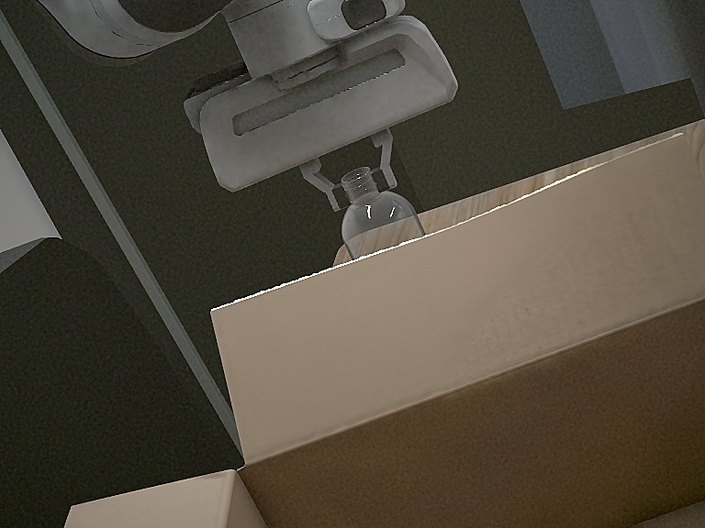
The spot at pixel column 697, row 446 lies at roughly 33 inches from the camera.
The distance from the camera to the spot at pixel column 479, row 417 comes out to 33 inches.
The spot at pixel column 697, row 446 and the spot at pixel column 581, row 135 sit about 71 inches from each other.
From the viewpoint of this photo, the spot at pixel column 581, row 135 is 103 inches away.
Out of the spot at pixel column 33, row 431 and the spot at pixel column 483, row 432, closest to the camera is the spot at pixel column 483, row 432.
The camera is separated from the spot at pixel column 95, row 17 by 43 inches.
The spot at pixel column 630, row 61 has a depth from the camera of 100 inches.
